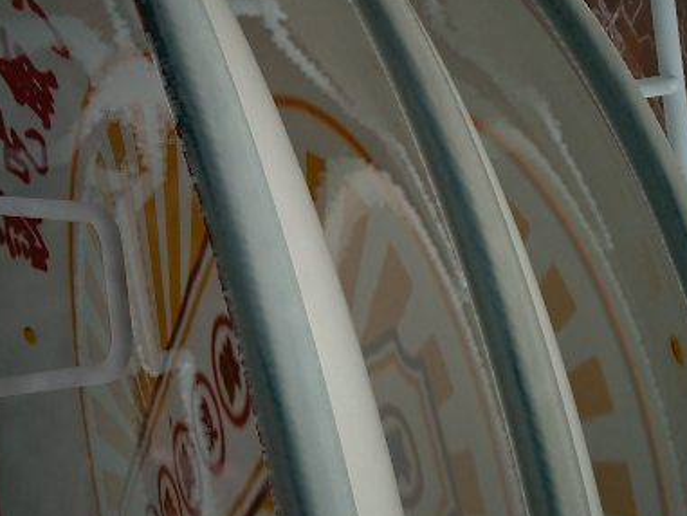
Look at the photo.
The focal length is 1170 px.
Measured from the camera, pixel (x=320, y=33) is 6 in away.
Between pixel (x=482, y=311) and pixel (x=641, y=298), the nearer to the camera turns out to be pixel (x=482, y=311).
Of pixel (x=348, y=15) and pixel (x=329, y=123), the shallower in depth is pixel (x=348, y=15).
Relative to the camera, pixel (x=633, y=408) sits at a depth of 6 in.
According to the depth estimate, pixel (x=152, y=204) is 6 in from the camera.
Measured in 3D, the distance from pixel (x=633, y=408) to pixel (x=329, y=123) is 2 in.
